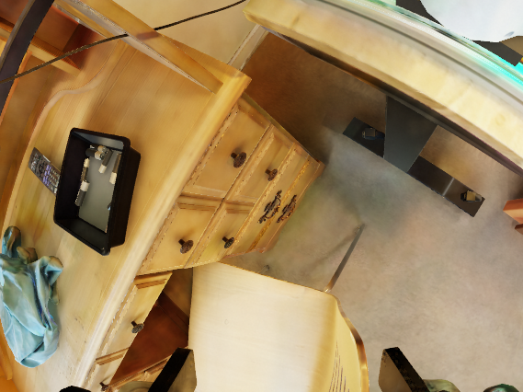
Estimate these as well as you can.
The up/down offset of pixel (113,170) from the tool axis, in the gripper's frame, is 9.8 cm up.
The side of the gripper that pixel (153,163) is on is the left.
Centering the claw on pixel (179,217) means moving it 16.8 cm left and 2.4 cm up.
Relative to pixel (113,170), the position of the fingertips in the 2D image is lower.
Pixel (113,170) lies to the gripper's left.
